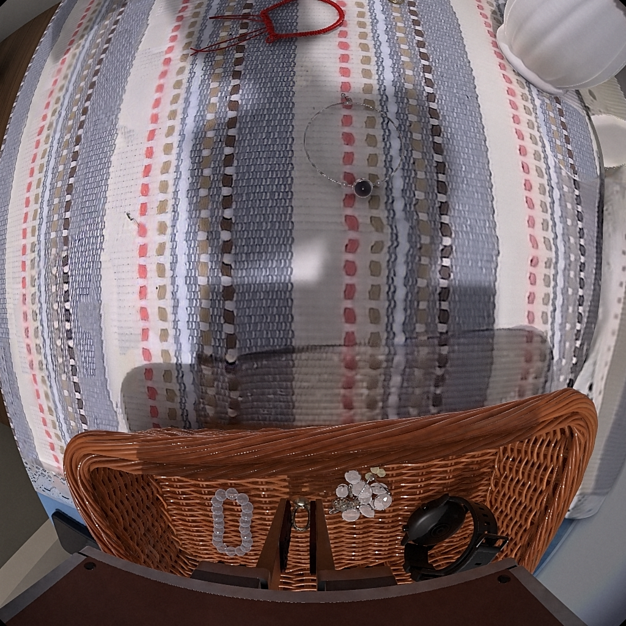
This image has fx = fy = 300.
Please find the distance between the translucent bead bracelet at pixel (246, 548) and the gripper's fingertips. Use m.
0.069 m
Please find the distance between the flower-shaped brooch and the gripper's fingertips. Use m.
0.039 m
Please find the distance between the black smartwatch and the gripper's fingertips. Use m.
0.093 m
